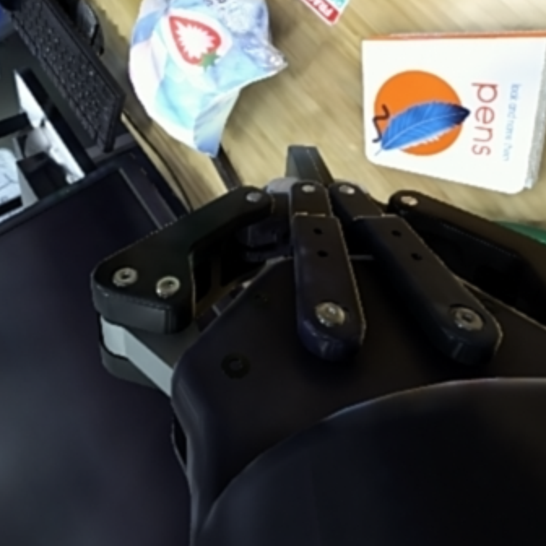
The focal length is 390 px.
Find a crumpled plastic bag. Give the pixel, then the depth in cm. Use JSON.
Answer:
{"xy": [189, 47], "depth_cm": 24.8}

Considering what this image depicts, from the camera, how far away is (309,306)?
0.262ft

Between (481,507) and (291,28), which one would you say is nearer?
(481,507)

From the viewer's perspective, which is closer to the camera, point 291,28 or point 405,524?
point 405,524

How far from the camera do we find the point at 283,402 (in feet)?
0.24

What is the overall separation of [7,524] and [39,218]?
28.2cm

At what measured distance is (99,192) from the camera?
462 millimetres

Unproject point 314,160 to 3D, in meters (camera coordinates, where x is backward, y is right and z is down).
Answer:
(-0.148, 0.015, -0.046)

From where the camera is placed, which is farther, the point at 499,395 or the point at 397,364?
the point at 397,364

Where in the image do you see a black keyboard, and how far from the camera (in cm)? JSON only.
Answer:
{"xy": [103, 114], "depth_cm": 46.3}

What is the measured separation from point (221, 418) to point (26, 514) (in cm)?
44.7

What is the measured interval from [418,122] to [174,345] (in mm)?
227

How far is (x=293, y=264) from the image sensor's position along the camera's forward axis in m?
0.10

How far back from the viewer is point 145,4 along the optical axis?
0.27 metres

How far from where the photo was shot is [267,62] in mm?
248

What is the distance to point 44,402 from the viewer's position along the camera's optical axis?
1.394 feet

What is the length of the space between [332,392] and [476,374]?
2.7 centimetres

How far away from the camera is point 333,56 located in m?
0.28

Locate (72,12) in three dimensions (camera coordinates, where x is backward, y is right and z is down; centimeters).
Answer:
(-49.5, -31.9, -40.9)
